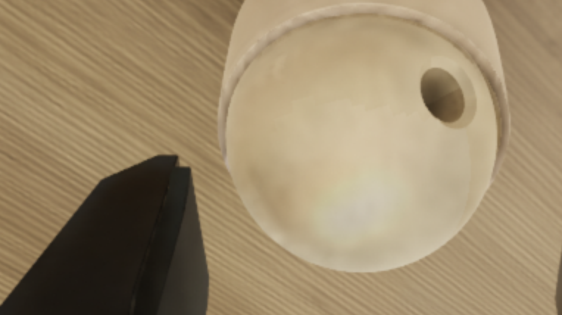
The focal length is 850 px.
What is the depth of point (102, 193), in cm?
11.0
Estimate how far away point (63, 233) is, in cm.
10.3
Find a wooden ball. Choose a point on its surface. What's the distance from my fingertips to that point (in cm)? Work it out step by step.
Where the fingertips would meet: at (382, 221), depth ≈ 12.3 cm
Wooden ball: at (377, 99), depth ≈ 11.5 cm
Forward = object depth - fingertip depth = 11.5 - 12.3 = -0.8 cm
Right of the fingertips ≈ -0.1 cm
Down from the fingertips ≈ -1.7 cm
Distance = √(forward² + right² + down²) = √((-0.8)² + (-0.1)² + (-1.7)²) = 1.9 cm
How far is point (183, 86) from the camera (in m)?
0.196
